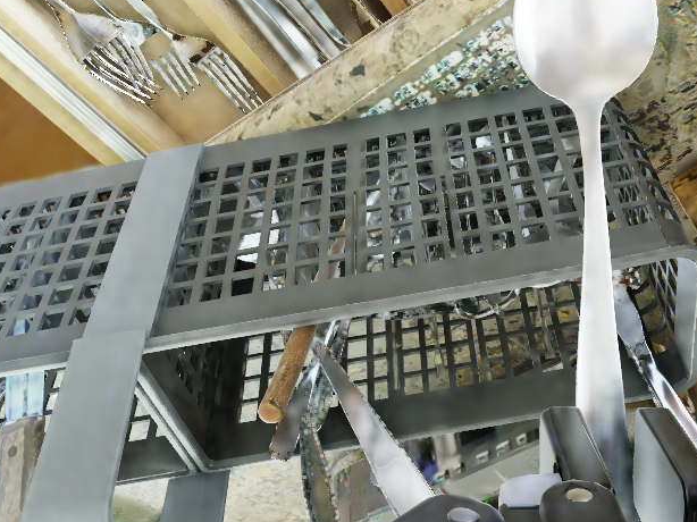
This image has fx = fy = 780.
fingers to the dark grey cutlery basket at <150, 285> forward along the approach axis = 0.173 metres
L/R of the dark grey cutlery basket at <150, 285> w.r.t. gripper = left
